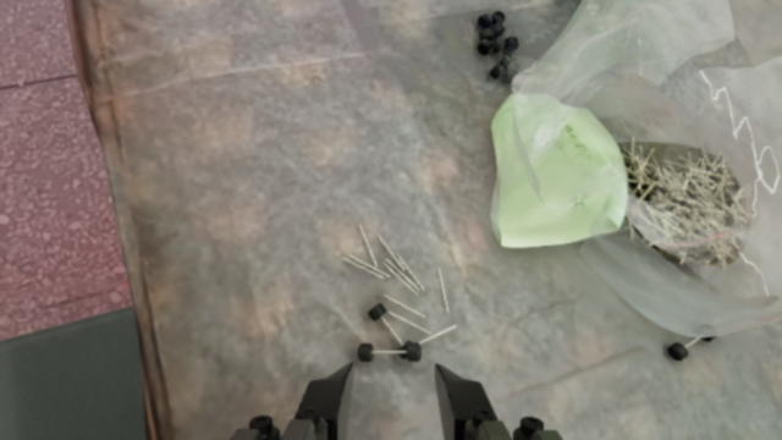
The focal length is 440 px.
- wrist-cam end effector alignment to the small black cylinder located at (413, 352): 1 cm right and 0 cm up
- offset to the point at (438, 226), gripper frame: 2 cm right, 6 cm up and 6 cm forward
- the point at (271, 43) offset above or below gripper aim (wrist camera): 16 cm up
